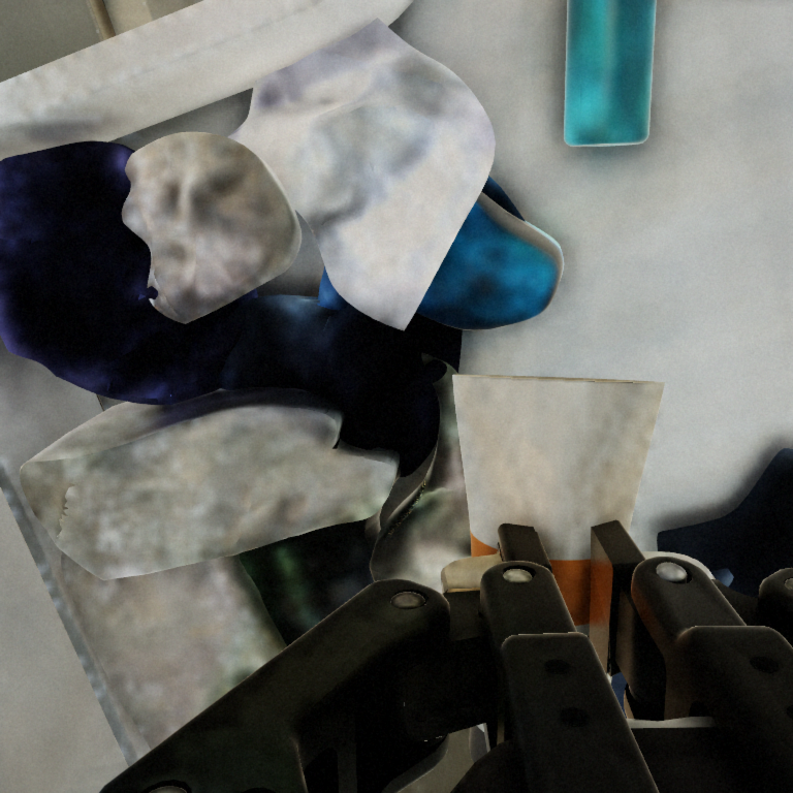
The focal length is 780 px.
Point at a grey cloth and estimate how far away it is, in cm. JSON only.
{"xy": [232, 218], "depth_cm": 22.5}
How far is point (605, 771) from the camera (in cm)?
7.7
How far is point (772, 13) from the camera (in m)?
0.250
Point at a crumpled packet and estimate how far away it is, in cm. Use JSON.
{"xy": [100, 477], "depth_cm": 23.2}
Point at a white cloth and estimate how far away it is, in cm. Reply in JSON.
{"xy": [385, 159], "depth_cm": 22.6}
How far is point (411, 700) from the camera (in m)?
0.115
